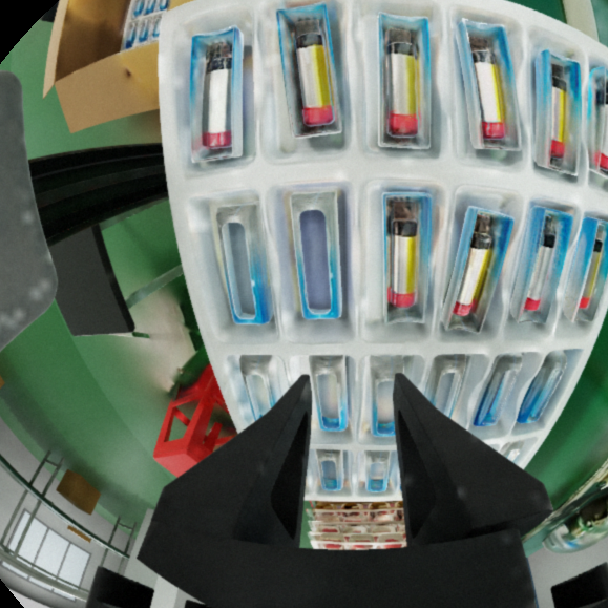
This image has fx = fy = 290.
Prompt: Between the plastic case located at column 311, row 198 and the red stool located at column 176, row 453, which is at greater depth?
Response: red stool

Prompt: Tell me which of pixel column 295, row 525 and pixel column 388, row 359 is more distant from the lens.
Response: pixel column 388, row 359

Prompt: Please give distance of the red stool located at column 176, row 453 from pixel column 246, row 74. Report lengths in centimeters. No need to be exact. Digits only.
Response: 122

Prompt: Please report the distance between the lens and pixel column 239, row 228. Report lengths in centimeters. No need to be exact. Digits only.
Response: 18

